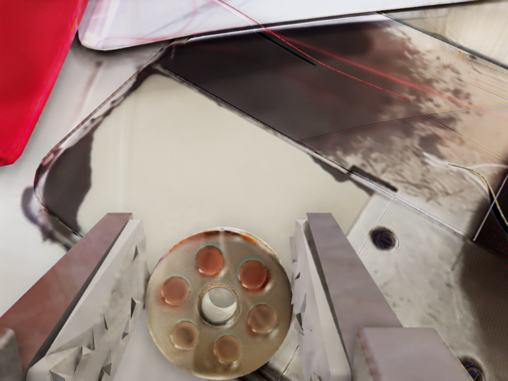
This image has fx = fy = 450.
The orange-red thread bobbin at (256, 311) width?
2.6 cm

